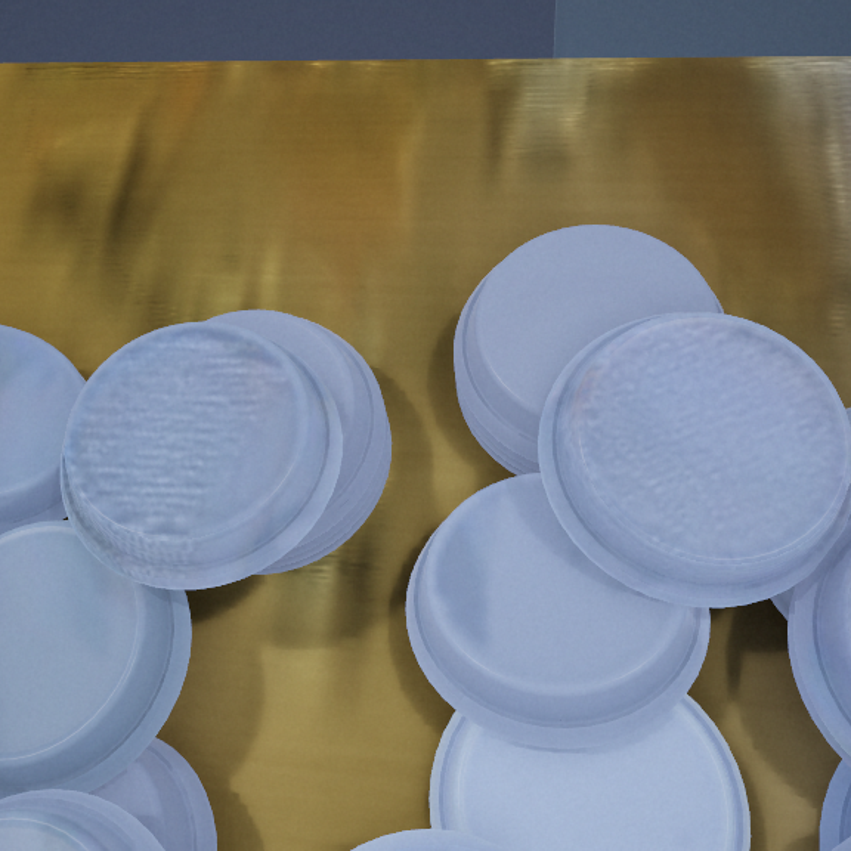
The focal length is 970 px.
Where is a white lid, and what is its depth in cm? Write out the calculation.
Location: (491, 659)
Opposite edges: (429, 537), (658, 720)
Size in pixels = sqrt((658 - 429)^2 + (720 - 537)^2) = 293 px
Physical size ≈ 7.6 cm
Depth = focal length * physical size / size in pixels = 970 * 7.6 / 293 = 25.2 cm
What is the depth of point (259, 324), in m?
0.306
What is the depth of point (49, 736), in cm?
25.3
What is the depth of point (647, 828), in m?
0.244
